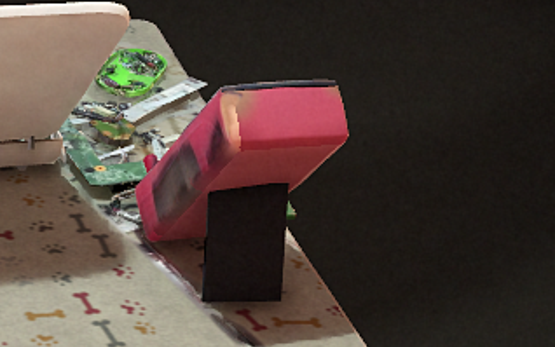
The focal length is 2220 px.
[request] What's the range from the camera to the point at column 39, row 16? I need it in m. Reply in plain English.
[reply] Roughly 1.31 meters from the viewpoint.
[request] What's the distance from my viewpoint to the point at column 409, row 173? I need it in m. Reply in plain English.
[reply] It's 3.22 meters away.
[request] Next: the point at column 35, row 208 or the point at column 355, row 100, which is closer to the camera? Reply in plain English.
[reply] Going with the point at column 35, row 208.
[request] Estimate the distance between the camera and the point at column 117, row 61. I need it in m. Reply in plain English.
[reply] The point at column 117, row 61 sits about 1.68 meters away.
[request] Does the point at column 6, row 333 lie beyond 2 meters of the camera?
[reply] No
